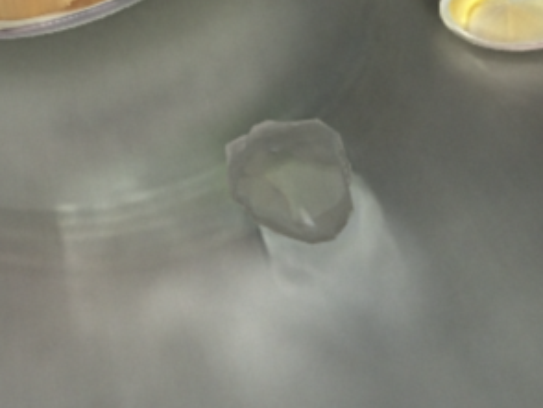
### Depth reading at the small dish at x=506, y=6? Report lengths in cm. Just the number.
38.0

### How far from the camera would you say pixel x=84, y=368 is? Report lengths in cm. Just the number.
28.2

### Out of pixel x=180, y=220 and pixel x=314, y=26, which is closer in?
pixel x=180, y=220

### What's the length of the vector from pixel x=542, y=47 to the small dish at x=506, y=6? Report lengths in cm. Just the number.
4.0

